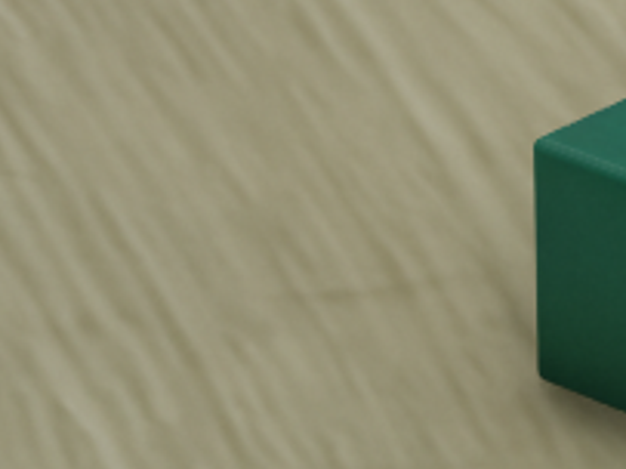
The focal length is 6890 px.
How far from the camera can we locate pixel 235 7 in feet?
2.344

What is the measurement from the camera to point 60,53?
0.705 m

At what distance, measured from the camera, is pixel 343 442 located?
624 mm

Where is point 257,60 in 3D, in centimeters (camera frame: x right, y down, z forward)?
(-0.6, -1.8, 70.2)

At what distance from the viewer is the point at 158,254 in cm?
66.1

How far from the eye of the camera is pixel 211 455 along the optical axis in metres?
0.623

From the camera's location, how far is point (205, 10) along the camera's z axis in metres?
0.714

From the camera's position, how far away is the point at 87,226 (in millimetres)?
667

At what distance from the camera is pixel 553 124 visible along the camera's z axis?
2.249 ft

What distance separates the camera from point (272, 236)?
26.14 inches
